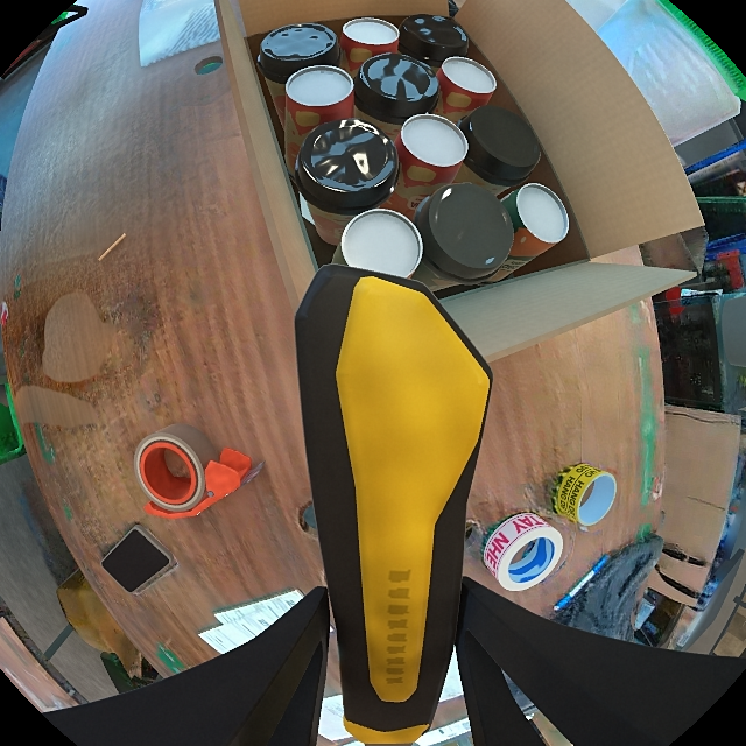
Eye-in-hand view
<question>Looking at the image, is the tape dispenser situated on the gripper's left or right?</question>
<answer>left</answer>
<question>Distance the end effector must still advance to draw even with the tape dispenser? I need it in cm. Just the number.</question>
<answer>22.9</answer>
